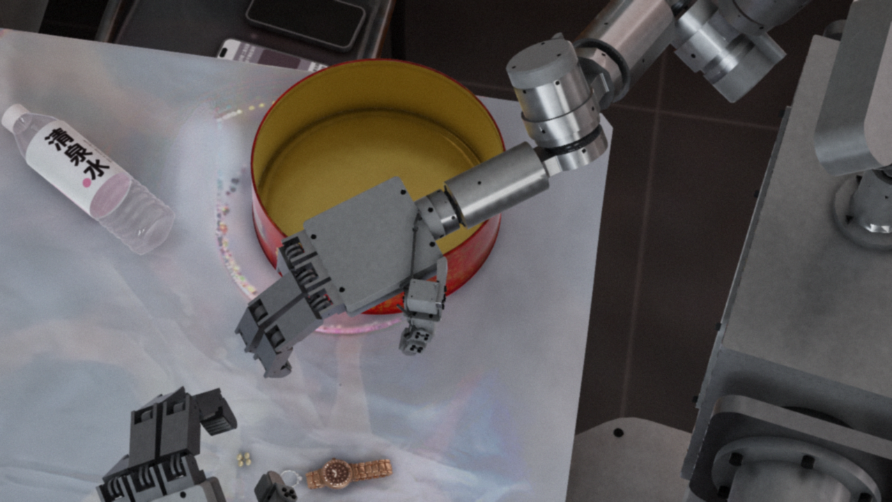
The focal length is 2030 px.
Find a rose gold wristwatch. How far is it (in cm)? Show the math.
Position in the image: (332, 476)
Endpoints: (306, 481), (389, 459)
Apparent span = √((389 - 306)² + (481 - 459)²) = 86 px
True span ≈ 8.6 cm
Depth = focal length · true span / apparent span = 2030 · 8.6 / 86 = 203.0 cm
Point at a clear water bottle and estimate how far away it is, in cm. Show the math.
Position in the image: (83, 183)
Endpoints: (17, 118), (165, 240)
Apparent span = √((165 - 17)² + (240 - 118)²) = 192 px
True span ≈ 21.3 cm
Depth = focal length · true span / apparent span = 2030 · 21.3 / 192 = 225.2 cm
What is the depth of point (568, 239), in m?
2.205
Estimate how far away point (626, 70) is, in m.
1.941
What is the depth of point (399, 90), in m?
2.259
